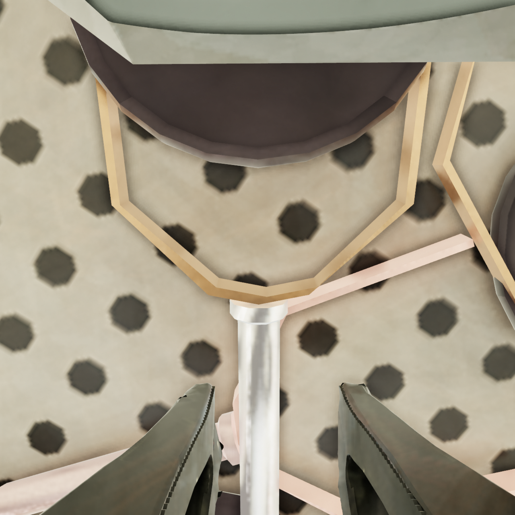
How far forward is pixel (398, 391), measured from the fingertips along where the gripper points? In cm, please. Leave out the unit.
1.9
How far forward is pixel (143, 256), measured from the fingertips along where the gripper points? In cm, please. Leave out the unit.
2.5
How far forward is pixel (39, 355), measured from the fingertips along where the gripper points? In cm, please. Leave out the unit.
2.1
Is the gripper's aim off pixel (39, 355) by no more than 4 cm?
No.
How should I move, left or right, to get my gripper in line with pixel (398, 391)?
right
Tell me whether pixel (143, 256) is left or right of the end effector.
left
